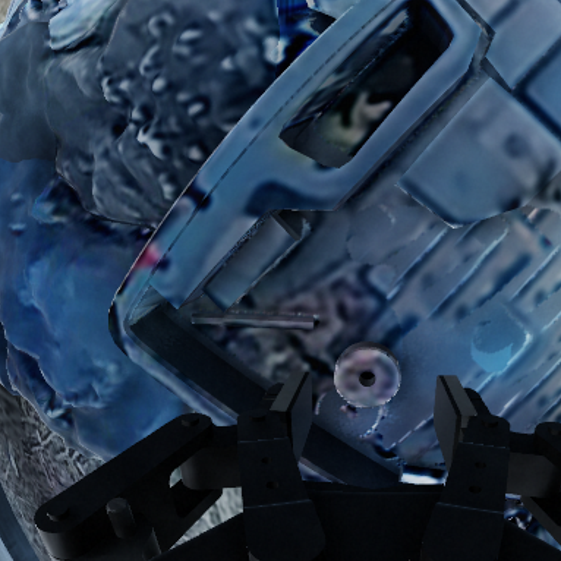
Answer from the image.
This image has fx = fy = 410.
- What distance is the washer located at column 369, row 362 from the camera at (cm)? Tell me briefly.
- Estimated at 18.5 centimeters.
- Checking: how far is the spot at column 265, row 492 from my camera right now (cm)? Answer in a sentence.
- It's roughly 6.9 centimeters from the lens.
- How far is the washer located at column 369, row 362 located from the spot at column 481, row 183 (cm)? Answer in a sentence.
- My estimate is 9.6 centimeters.
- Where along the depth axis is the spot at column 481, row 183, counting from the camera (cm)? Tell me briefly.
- About 16.2 centimeters.
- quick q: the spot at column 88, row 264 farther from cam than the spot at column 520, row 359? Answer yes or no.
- Yes
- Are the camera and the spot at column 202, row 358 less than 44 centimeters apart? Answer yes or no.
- Yes
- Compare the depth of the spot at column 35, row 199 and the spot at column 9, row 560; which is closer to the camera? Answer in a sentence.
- The spot at column 35, row 199 is closer.
